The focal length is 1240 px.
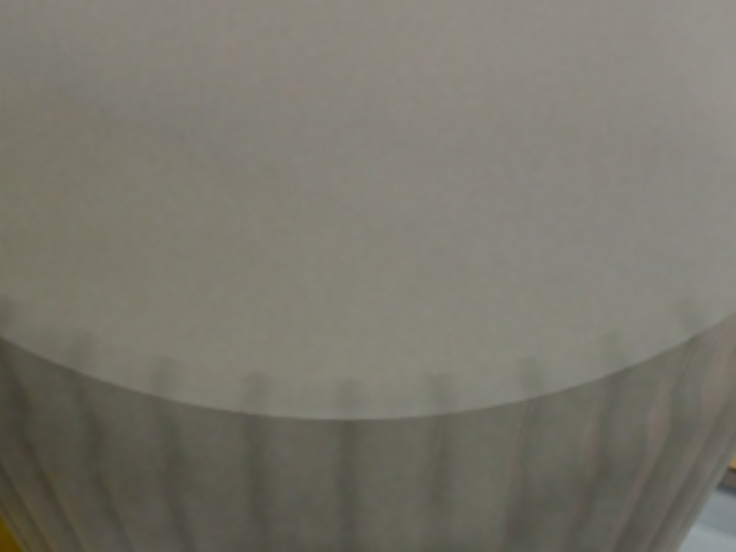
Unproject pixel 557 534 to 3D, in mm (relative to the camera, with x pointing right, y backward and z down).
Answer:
(13, -86, 18)

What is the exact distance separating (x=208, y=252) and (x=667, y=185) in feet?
0.092

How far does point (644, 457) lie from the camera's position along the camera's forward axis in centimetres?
8.0

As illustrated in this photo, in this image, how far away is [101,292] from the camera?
7.1cm

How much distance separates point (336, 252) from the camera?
2.86 inches

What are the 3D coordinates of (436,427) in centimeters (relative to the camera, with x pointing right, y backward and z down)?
(0.4, -7.0, 0.9)

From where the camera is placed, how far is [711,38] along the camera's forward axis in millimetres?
81

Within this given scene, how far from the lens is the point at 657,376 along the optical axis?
0.073m

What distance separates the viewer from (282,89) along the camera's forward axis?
0.079 m

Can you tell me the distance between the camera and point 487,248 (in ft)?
0.239

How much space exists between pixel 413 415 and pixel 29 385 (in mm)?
24

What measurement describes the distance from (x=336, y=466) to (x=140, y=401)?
0.040 feet

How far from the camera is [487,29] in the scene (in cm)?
8.1

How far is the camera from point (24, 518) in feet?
0.336

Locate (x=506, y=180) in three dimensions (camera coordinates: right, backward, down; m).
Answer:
(0.008, -0.075, -0.006)

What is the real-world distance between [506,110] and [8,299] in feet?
0.106

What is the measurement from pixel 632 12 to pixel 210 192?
3.1cm
